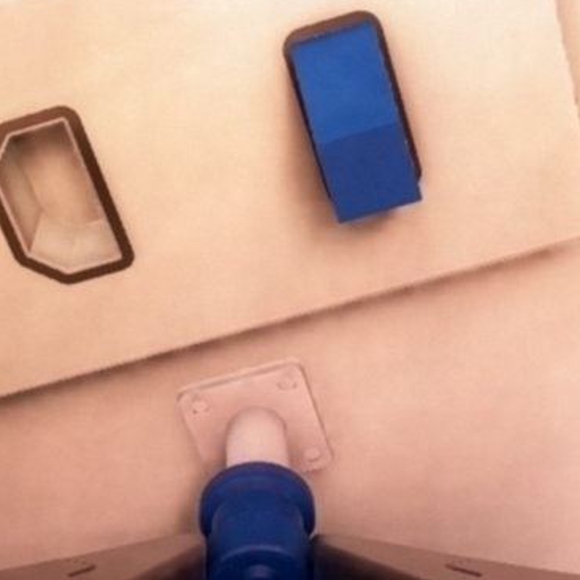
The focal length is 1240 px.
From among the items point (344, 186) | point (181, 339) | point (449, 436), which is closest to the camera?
point (344, 186)

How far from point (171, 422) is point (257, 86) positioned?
0.180 feet

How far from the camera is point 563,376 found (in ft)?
0.57

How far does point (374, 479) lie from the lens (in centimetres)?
18.0

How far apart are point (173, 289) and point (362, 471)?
4.4 cm

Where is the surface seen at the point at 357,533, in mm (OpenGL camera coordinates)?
(10, -35, -185)

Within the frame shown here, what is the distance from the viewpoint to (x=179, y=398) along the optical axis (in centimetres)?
17.0

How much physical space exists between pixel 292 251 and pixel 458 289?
0.03 m

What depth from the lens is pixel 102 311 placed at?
6.06 inches

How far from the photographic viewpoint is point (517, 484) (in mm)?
182

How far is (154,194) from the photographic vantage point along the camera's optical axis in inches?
5.75

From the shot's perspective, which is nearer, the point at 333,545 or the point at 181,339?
the point at 333,545

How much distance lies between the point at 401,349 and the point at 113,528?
51 mm

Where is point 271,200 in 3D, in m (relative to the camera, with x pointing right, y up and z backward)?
(-0.002, 0.011, -0.147)

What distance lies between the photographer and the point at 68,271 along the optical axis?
151mm

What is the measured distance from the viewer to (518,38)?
0.454ft

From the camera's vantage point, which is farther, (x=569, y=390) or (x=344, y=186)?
(x=569, y=390)
